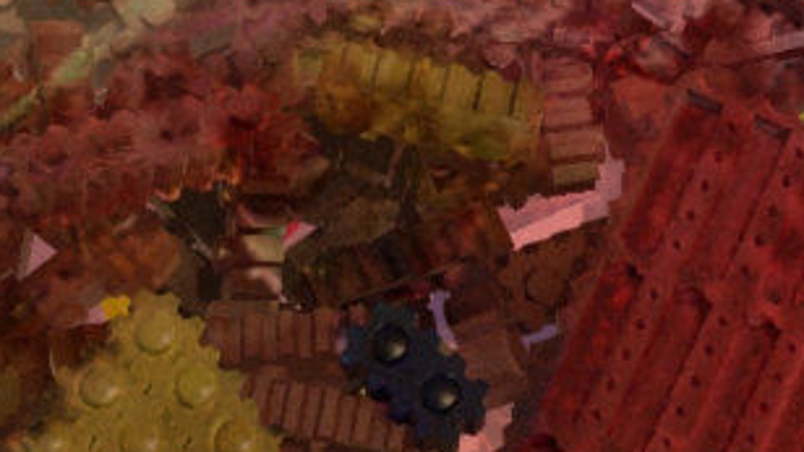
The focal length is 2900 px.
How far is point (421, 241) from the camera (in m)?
0.308
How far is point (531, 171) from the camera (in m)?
0.312
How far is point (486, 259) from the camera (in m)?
0.307
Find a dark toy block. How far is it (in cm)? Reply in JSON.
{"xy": [437, 419], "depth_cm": 29.4}
